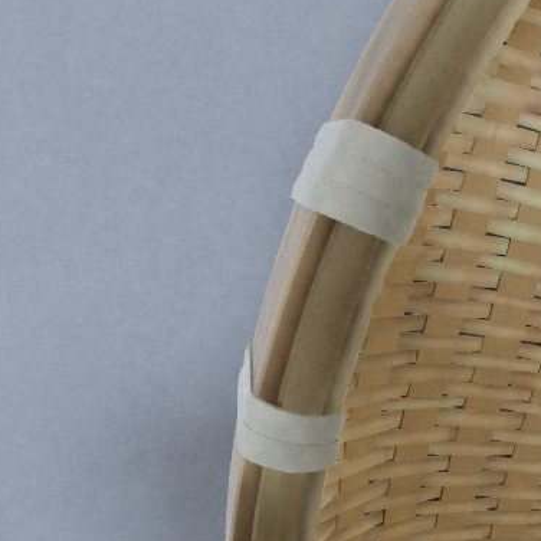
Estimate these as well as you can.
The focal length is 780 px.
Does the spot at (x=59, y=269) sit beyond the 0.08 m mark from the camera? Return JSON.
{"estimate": true}
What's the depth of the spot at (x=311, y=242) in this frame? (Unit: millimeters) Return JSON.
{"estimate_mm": 74}
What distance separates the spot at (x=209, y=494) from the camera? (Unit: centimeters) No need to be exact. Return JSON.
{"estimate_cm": 17}
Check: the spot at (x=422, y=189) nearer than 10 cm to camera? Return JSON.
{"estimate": true}
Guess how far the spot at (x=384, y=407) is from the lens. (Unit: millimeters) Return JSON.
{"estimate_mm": 156}
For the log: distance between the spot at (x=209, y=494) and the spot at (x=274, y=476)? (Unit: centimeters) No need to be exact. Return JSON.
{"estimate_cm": 9}
